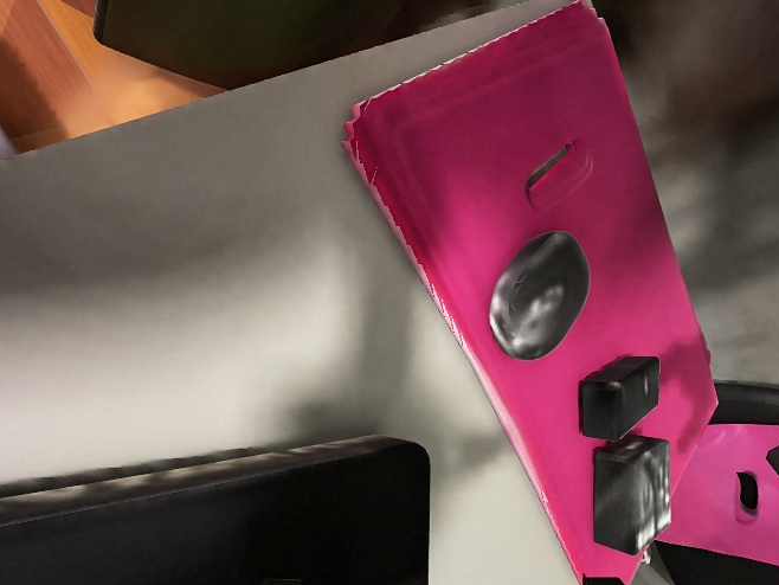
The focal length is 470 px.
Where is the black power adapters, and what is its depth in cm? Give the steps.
Pixel: (632, 384)
Edges: (618, 361), (637, 553)
Size in pixels = √((637 - 618)² + (553 - 361)²) = 193 px
True size ≈ 13.0 cm
Depth = focal length × true size / size in pixels = 470 × 13.0 / 193 = 31.7 cm
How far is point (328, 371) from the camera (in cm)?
21.7
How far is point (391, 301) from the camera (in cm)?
24.1
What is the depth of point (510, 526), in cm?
29.6
